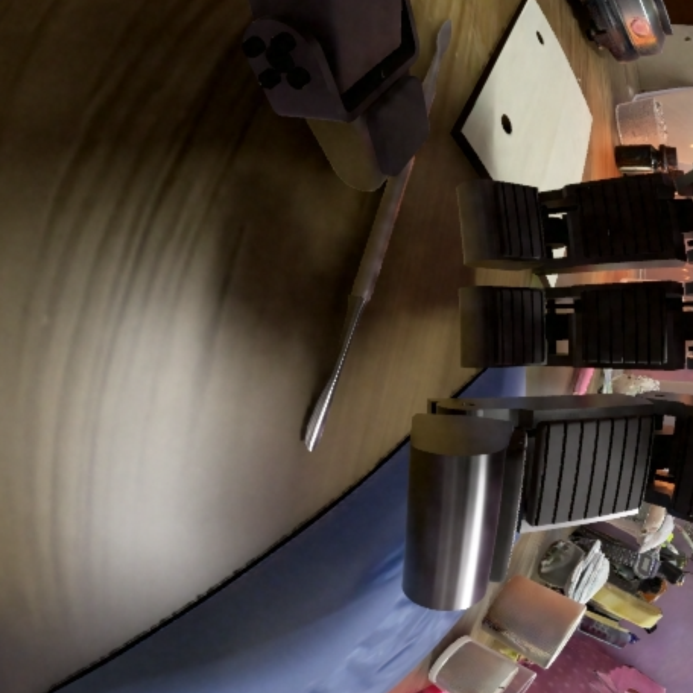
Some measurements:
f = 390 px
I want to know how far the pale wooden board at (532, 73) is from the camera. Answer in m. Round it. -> It's about 0.15 metres away.
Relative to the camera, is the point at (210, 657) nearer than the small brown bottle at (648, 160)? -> Yes
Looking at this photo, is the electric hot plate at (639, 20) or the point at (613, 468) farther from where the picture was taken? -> The more distant is the electric hot plate at (639, 20).
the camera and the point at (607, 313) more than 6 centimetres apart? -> Yes
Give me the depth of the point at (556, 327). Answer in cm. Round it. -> 11 centimetres or so.
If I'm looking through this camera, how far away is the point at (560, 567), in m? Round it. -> It's roughly 0.28 metres from the lens.
